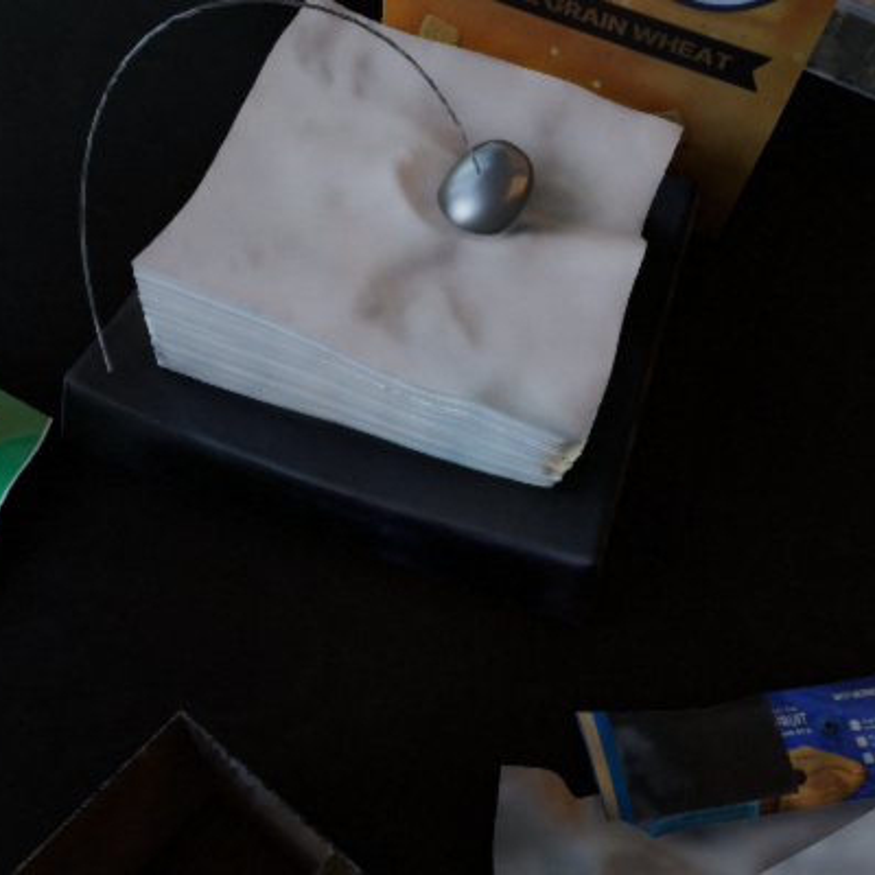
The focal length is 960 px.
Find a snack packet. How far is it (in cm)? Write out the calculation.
Position in the image: (860, 720)
Endpoints: (752, 695), (771, 815)
Size in the image = √((771 - 752)² + (815 - 695)²) = 121 px
True size ≈ 4.4 cm
Depth = focal length · true size / size in the image = 960 · 4.4 / 121 = 34.9 cm
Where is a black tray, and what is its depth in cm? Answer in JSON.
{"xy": [132, 412], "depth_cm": 37.0}
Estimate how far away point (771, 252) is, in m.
0.51
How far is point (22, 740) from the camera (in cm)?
34.3
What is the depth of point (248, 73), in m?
0.53
